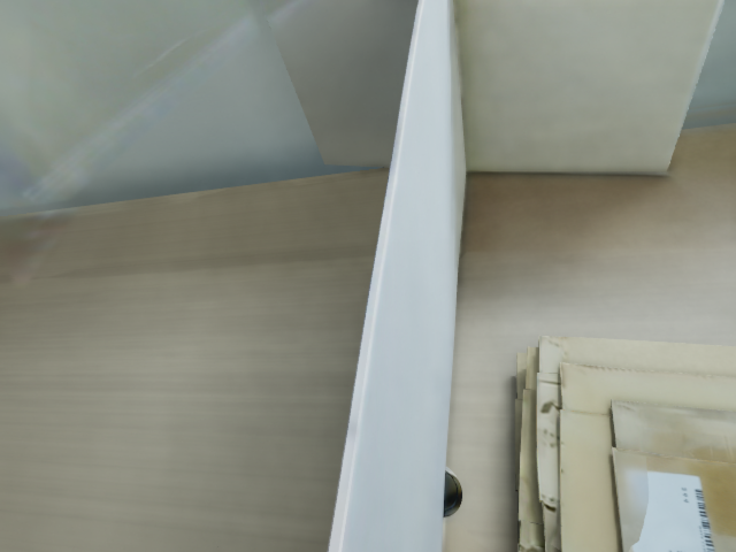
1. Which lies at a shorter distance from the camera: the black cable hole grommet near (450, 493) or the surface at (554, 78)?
black cable hole grommet near (450, 493)
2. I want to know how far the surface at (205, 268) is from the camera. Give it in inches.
33.4
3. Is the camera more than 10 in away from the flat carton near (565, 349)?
Yes
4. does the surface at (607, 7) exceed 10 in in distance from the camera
Yes
